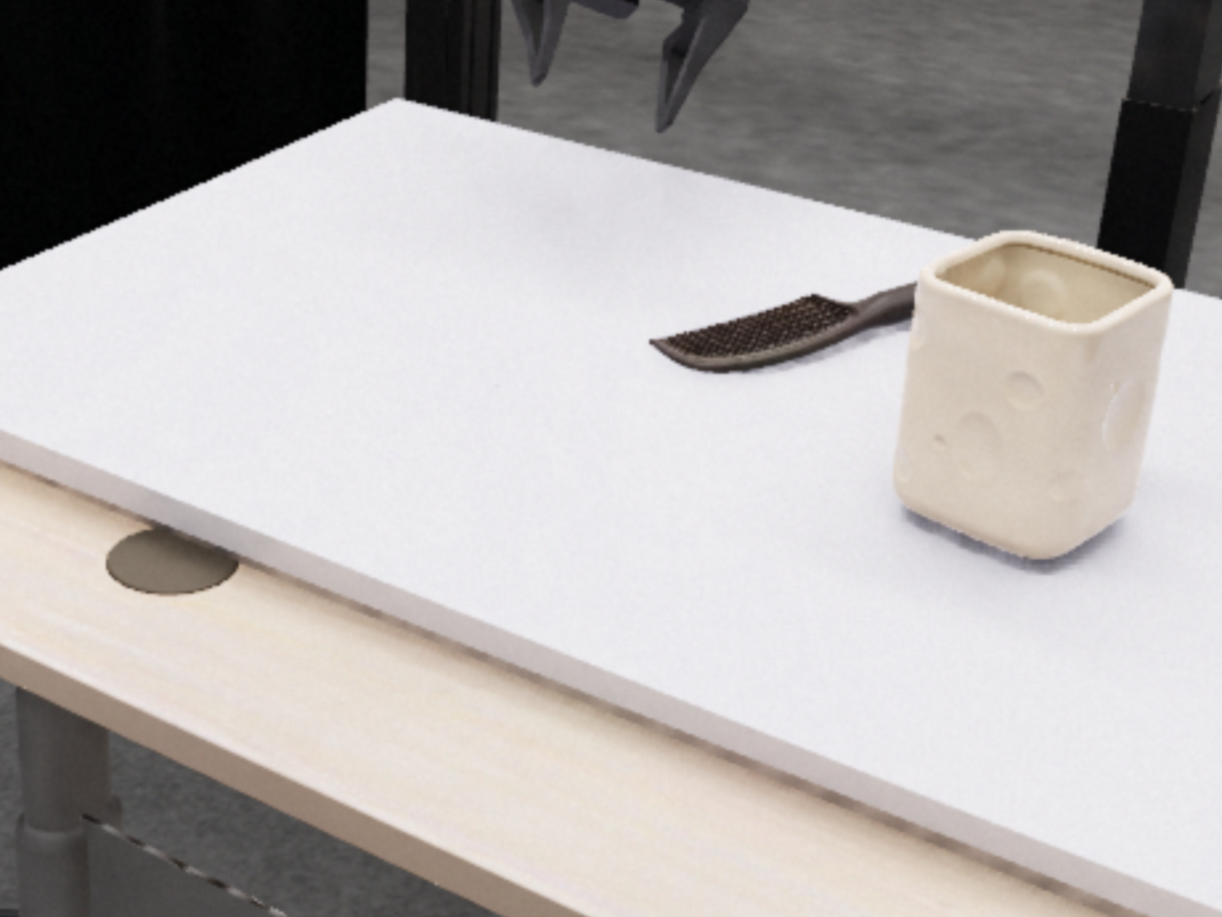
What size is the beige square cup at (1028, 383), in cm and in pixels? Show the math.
Physical size ≈ 13.5 cm
Opposite edges: (1000, 548), (1054, 239)
Size in pixels = √((1054 - 1000)² + (548 - 239)²) = 314 px
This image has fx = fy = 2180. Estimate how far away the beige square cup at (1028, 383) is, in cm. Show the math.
Distance = focal length × physical size / size in pixels = 2180 × 13.5 / 314 = 93.7 cm
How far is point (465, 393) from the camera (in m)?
1.033
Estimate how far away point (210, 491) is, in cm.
94.1
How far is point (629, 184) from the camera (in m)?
1.286
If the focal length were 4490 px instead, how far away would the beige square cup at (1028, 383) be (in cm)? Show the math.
Distance = focal length × physical size / size in pixels = 4490 × 13.5 / 314 = 193.0 cm
